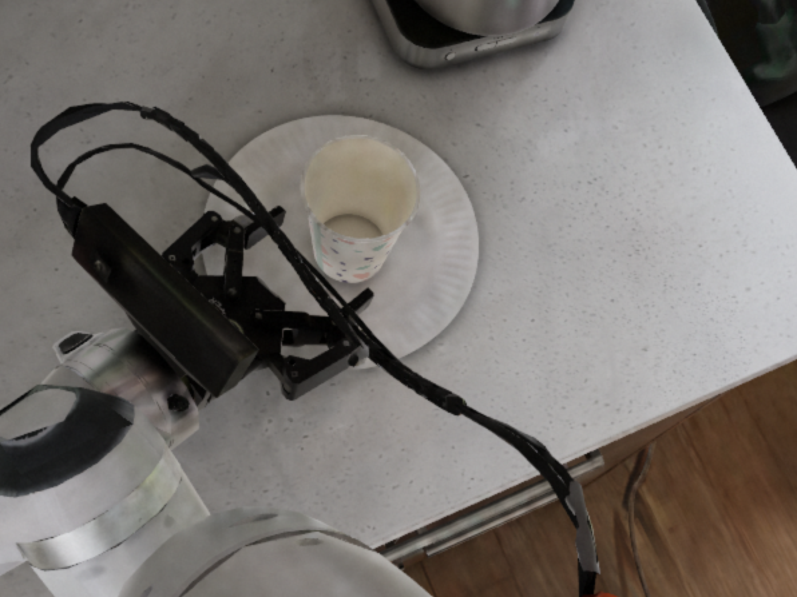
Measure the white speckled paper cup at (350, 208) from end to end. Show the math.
Real size ≈ 8.4 cm
Edges: (309, 218), (419, 193)
Size in pixels = √((419 − 309)² + (218 − 193)²) = 113 px
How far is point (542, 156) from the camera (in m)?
0.906
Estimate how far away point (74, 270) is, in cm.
79.8
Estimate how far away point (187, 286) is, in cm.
61.9
